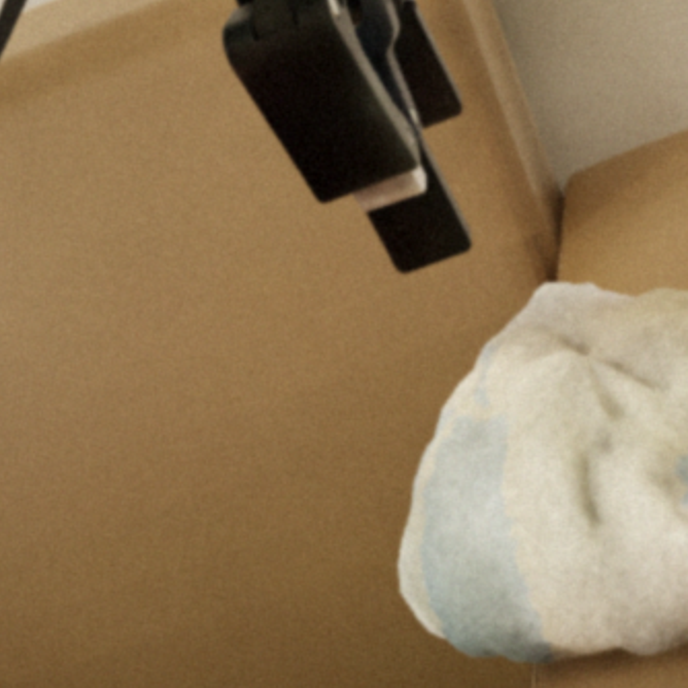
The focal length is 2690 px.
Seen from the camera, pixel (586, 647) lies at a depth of 82 cm.
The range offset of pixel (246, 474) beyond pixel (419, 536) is 36 cm.
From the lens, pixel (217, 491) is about 123 cm away.
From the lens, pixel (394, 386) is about 121 cm away.
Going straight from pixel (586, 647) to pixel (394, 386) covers 40 cm.
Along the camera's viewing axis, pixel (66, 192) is 124 cm out.
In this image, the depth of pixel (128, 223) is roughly 123 cm.
